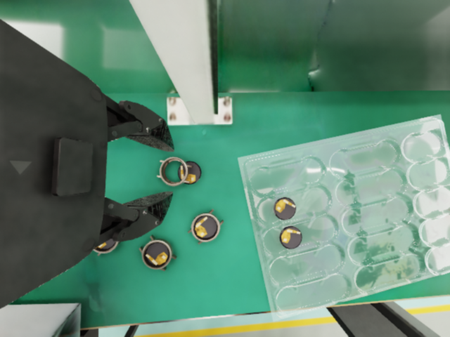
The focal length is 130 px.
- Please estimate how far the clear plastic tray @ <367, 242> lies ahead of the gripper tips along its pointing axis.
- About 4.8 centimeters.
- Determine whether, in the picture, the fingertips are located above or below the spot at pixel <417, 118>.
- Below.
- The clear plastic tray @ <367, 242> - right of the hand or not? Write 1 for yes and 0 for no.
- 1
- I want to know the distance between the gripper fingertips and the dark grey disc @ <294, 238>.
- About 21.9 centimeters.
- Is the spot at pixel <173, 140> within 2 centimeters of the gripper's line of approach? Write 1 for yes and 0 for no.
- 0
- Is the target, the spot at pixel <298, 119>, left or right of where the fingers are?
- Right.
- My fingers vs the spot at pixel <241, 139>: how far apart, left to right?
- Right by 10.4 centimeters.
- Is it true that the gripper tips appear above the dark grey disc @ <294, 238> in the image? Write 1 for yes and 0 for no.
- 1.
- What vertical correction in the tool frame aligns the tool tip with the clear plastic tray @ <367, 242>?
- Down by 11.8 centimeters.
